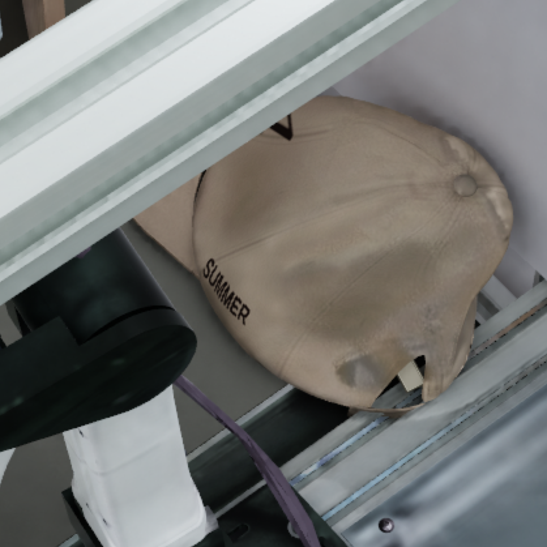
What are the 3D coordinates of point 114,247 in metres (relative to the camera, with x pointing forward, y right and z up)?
(1.465, -0.074, 0.012)

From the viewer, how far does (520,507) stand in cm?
184.9

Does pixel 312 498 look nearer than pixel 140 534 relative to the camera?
No

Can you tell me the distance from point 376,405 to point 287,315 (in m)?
0.078

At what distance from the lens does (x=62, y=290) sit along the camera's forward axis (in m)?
1.451

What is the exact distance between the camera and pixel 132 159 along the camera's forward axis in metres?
0.794

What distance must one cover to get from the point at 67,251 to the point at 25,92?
0.143 feet

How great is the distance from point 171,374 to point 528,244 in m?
0.495

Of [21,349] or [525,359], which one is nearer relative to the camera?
[21,349]

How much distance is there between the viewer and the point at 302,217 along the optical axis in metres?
1.882

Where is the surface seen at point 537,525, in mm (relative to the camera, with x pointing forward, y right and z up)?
(1843, 155, -148)

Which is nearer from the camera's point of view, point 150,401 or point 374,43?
point 374,43

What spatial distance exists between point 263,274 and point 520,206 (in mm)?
163

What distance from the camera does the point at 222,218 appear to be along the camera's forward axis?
191.8 cm

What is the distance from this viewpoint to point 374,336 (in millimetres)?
1878

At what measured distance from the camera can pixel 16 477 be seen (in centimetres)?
185.8

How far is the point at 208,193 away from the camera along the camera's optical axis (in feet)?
6.354

